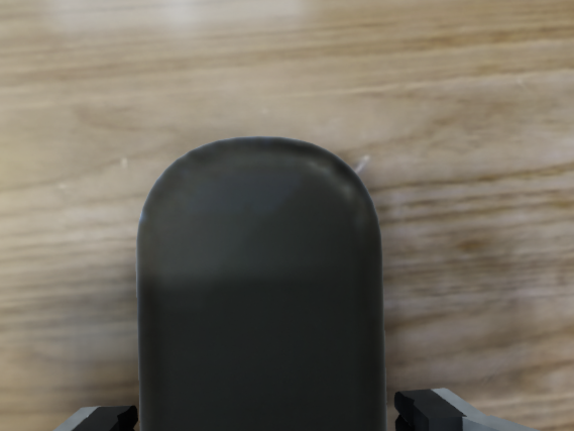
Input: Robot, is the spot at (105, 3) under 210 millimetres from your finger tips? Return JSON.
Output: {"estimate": true}
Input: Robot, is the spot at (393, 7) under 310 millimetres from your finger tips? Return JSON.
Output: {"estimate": true}
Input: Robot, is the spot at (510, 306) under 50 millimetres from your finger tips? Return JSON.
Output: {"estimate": false}
